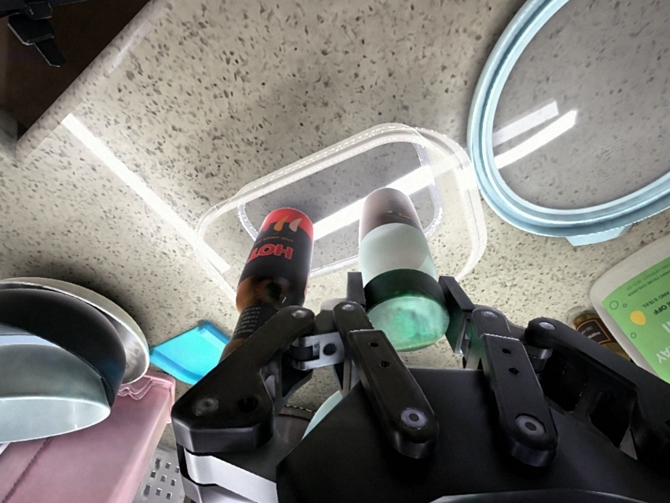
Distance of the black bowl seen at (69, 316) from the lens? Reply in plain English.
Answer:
About 301 mm from the camera.
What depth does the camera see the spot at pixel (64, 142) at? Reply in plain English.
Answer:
The spot at pixel (64, 142) sits about 252 mm away.
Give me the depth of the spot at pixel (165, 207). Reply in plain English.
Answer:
Maybe 281 mm.
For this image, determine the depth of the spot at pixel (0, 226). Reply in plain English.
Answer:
Maybe 303 mm.
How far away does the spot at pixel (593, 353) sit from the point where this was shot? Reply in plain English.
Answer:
About 100 mm.
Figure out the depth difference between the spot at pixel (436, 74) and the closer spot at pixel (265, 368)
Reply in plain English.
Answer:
118 mm behind.
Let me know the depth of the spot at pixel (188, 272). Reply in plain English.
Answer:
326 mm or so.
